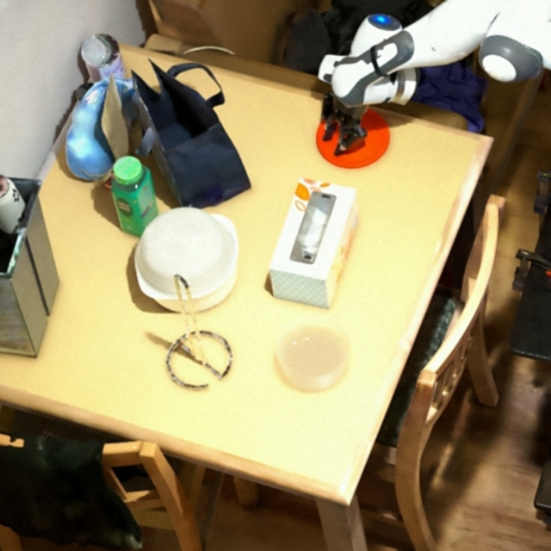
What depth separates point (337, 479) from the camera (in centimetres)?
429.6

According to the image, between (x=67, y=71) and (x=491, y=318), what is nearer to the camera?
(x=67, y=71)

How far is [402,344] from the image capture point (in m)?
4.442

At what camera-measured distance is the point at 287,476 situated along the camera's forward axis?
430.9 centimetres

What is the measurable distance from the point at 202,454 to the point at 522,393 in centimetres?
114.9

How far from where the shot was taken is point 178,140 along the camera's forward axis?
475.2cm

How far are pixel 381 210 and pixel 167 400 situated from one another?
0.617 metres

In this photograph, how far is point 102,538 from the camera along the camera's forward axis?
4475 millimetres

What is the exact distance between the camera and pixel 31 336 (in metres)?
4.427

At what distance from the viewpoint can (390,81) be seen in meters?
4.401

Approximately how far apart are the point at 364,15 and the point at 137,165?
0.874m

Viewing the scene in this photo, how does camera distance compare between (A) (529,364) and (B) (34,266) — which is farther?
(A) (529,364)

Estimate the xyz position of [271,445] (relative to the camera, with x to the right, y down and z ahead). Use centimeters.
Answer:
(-0.8, 33.5, 434.7)

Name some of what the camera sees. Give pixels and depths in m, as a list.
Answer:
- clear bowl [328, 346]: 4.446 m
- tissue box [305, 228]: 4.467 m
- brown flat sheet [116, 124]: 4.622 m
- green bottle [136, 218]: 4.565 m
- navy tote bag [187, 164]: 4.533 m
- black jacket [44, 474]: 4.288 m

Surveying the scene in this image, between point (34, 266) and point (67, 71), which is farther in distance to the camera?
point (67, 71)

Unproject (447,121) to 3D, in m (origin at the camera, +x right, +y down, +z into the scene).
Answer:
(0.376, -0.336, 4.818)

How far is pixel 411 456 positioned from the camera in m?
4.579

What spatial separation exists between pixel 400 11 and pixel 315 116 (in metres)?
0.507
